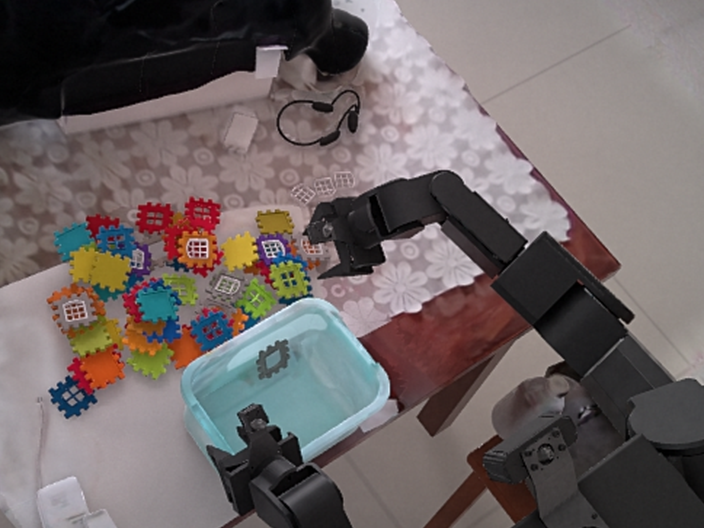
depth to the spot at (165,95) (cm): 188
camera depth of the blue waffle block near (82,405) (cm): 172
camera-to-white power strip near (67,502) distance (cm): 162
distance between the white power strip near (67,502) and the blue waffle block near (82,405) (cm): 15
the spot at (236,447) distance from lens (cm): 174
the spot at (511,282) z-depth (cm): 167
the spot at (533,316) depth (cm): 168
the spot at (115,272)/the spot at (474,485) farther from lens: spot at (474,485)
